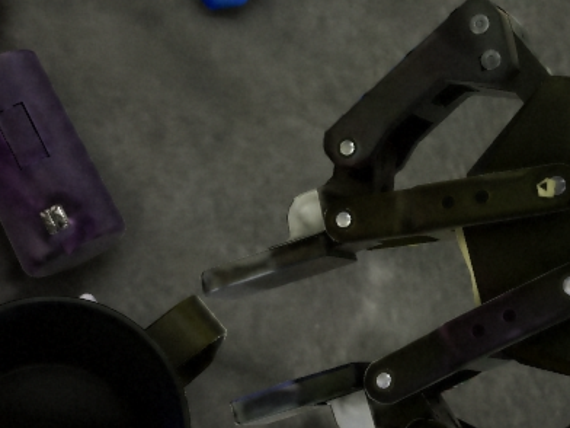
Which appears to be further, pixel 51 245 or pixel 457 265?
pixel 457 265

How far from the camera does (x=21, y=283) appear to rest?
650mm

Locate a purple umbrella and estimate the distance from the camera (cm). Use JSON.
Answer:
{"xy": [23, 133], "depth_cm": 62.4}

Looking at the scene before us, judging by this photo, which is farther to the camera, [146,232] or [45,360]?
[146,232]

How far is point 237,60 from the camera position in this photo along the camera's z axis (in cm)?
68.5

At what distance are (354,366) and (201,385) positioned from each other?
0.185 metres

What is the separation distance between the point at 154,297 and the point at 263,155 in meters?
0.069

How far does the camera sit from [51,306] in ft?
1.742

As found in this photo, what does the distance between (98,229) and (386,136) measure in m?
0.178

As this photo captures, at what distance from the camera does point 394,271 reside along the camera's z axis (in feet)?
2.206

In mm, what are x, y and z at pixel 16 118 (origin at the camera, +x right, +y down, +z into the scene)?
(-93, -33, 625)

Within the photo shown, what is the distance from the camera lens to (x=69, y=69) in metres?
0.676

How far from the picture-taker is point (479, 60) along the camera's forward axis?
45.9cm

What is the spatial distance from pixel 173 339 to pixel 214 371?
0.106 m

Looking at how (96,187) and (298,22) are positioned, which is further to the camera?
(298,22)

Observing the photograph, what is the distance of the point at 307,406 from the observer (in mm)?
481

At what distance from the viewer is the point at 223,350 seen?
65.1 centimetres

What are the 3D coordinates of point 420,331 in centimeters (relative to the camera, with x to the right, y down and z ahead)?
(5.1, 4.4, 66.7)
